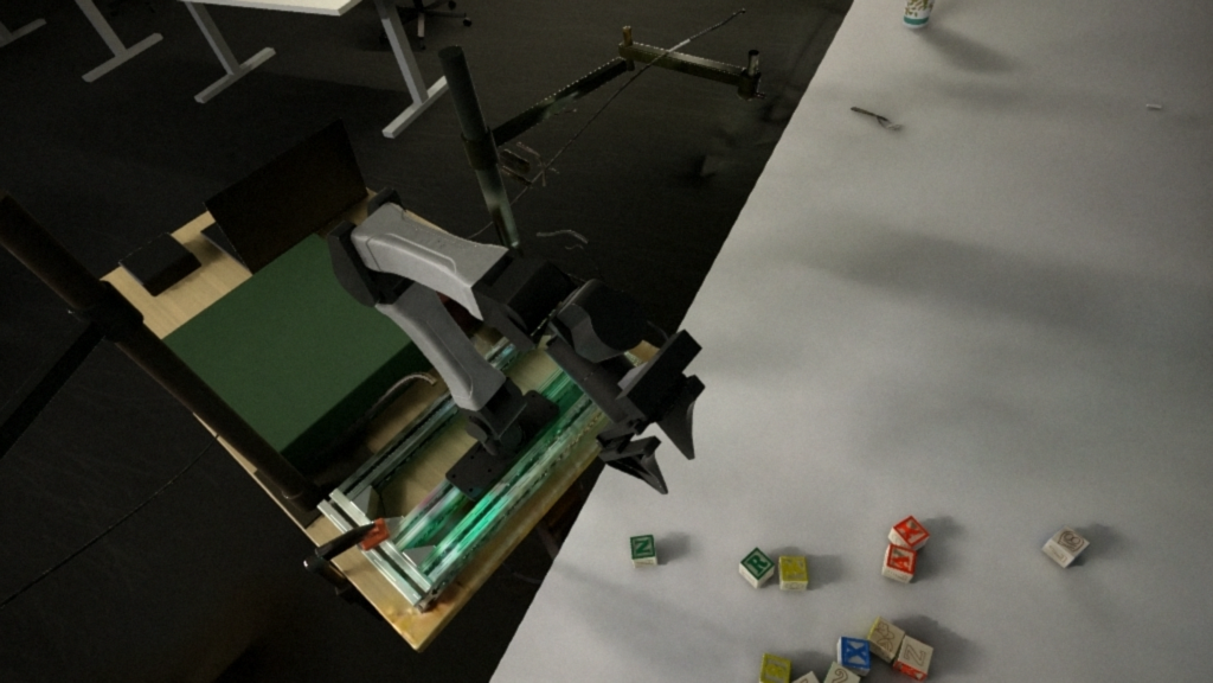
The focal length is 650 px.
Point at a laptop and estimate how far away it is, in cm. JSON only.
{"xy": [271, 212], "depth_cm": 136.5}
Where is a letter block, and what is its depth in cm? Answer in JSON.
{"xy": [880, 636], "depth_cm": 71.8}
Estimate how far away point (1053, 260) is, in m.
1.061
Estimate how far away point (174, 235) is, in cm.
156.5
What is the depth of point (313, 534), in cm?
101.9
